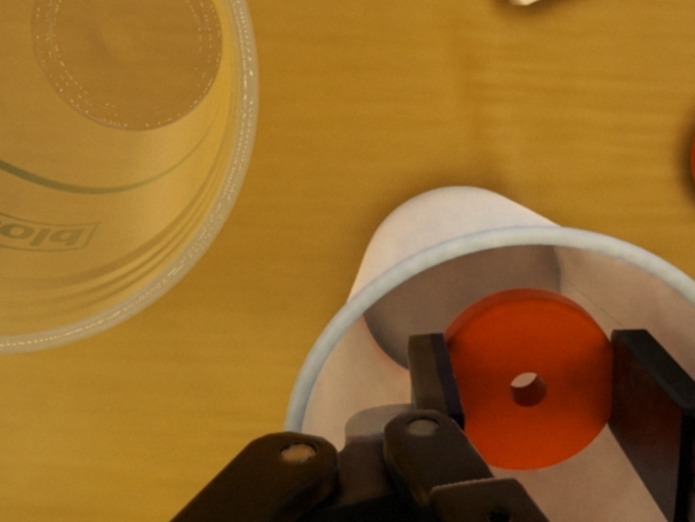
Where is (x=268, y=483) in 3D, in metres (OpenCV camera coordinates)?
(-0.010, 0.029, 0.111)

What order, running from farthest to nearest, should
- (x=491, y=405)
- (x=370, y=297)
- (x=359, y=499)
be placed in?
1. (x=491, y=405)
2. (x=370, y=297)
3. (x=359, y=499)

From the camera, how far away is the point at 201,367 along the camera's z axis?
0.865 ft

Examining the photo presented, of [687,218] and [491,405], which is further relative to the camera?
[687,218]

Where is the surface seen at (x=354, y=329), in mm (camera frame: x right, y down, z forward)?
(2, 19, 231)

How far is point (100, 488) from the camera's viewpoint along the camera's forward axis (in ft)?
0.904

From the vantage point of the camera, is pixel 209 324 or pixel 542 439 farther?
pixel 209 324

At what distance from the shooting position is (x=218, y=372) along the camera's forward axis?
0.264 meters

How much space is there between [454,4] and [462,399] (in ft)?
0.392

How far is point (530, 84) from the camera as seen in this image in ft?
0.780

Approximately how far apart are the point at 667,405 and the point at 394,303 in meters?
0.119

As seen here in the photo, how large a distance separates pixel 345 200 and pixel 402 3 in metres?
0.059

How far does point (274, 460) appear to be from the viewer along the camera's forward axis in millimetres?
116

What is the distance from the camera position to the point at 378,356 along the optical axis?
0.246 m

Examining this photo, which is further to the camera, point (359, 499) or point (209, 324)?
point (209, 324)

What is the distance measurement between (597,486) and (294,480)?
10.9 centimetres

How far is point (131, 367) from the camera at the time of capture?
26.4cm

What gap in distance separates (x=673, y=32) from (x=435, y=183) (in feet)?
0.268

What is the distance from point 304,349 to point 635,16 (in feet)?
0.459

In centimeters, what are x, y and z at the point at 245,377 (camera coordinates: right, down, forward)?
(-3.2, 3.6, 26.4)

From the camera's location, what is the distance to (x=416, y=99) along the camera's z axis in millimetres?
239

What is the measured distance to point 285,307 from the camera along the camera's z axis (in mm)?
258

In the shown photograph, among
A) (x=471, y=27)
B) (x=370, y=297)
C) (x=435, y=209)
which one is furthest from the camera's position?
(x=471, y=27)
